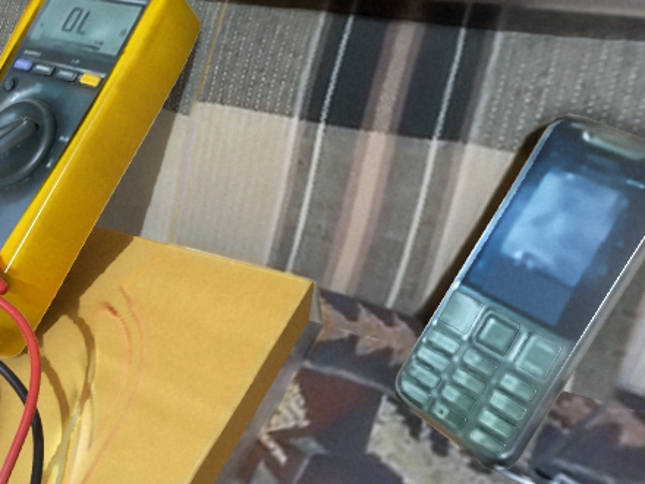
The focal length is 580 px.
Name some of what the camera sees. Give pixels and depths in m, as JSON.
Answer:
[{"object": "yellow multimeter", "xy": [50, 191], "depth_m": 0.236}, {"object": "feature phone", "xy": [565, 255], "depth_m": 0.196}]

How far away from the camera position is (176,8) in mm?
261

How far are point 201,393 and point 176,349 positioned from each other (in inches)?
1.02

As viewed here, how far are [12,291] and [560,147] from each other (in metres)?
0.22

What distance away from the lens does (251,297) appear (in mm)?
254

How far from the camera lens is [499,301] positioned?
203 mm

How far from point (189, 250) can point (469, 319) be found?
0.14 metres

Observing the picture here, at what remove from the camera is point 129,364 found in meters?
0.24

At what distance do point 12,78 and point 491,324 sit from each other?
24.2 centimetres

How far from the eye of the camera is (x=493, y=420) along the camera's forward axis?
0.641 ft

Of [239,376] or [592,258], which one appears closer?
[592,258]

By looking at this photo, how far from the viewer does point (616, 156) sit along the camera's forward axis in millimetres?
195

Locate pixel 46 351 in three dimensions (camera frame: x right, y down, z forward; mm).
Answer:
(-120, 47, 250)

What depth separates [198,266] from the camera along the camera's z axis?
27.3 centimetres

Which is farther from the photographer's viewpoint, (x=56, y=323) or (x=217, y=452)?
(x=56, y=323)

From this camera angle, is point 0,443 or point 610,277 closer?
point 610,277

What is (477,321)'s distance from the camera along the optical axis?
0.20 metres

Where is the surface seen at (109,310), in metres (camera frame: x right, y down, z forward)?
(-0.097, 0.031, 0.261)
